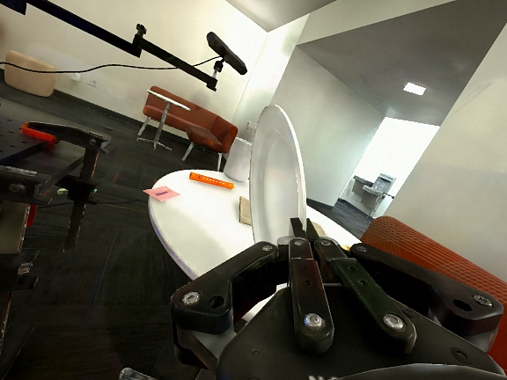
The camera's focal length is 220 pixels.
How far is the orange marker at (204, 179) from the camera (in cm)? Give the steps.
Physical span ≈ 9.5 cm
Edges: (189, 175), (226, 185)
Span in pixels = √((226 − 189)² + (185 − 175)²) = 38 px
Distance = focal length × physical span / span in pixels = 220 × 9.5 / 38 = 55.0 cm
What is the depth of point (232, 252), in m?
0.33
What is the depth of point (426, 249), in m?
0.97
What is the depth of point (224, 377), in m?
0.06
